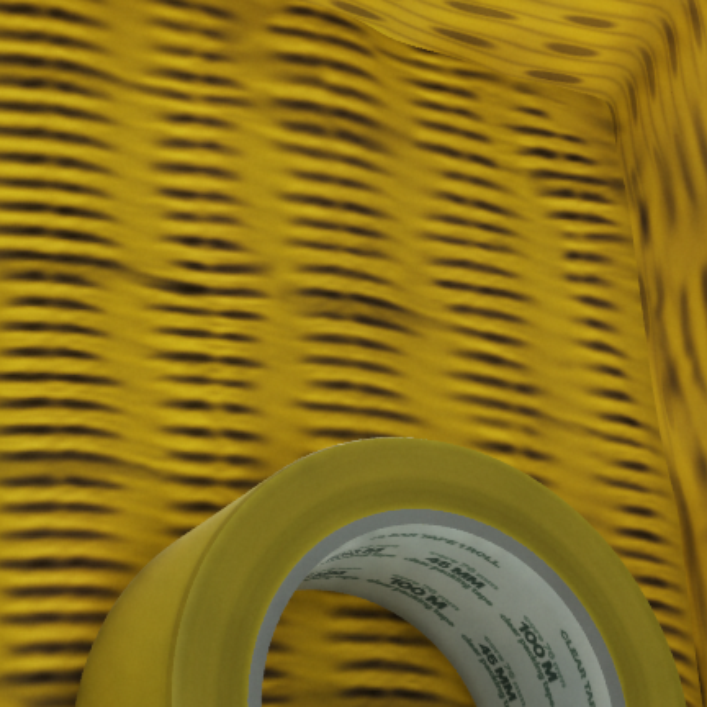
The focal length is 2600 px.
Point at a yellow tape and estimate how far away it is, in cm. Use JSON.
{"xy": [477, 545], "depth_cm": 50.4}
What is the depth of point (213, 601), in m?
0.465
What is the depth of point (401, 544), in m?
0.505
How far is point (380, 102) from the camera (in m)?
0.588
